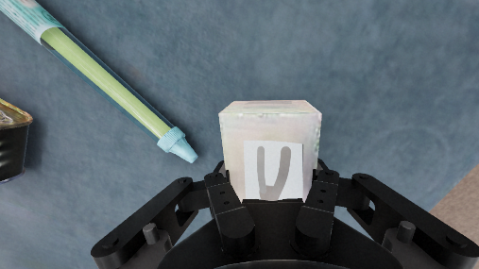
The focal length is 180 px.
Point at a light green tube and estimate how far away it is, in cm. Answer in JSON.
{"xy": [82, 60], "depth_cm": 17.8}
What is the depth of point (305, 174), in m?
0.123
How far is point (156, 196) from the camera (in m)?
0.096
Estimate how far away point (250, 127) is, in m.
0.114
